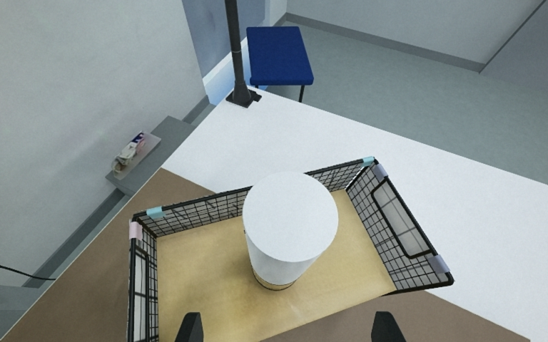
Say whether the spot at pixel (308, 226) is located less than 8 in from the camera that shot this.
yes
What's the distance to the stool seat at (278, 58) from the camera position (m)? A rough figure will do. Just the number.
1.37
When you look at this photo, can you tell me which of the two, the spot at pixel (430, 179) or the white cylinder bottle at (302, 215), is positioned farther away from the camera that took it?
spot at pixel (430, 179)
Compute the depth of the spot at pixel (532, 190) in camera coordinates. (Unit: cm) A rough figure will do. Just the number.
54
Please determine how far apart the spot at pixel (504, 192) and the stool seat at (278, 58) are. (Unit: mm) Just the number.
1235
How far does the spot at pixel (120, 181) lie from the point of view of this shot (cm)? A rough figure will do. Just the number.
112
